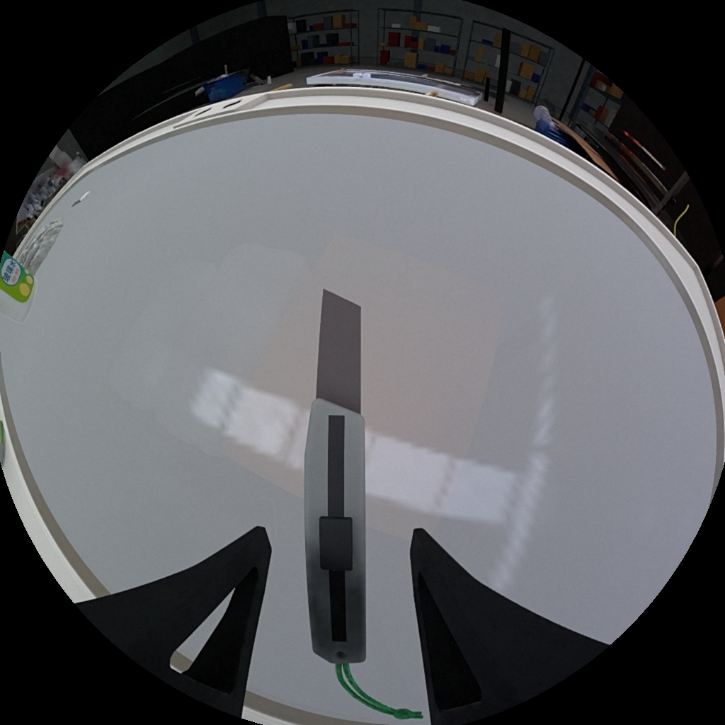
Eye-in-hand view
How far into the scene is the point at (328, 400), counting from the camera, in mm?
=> 102 mm
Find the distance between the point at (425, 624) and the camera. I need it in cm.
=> 4.4 cm
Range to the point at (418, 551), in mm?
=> 62 mm
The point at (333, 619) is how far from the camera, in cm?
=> 6.5 cm
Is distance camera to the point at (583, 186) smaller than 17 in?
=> yes
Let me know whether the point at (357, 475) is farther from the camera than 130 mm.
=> no
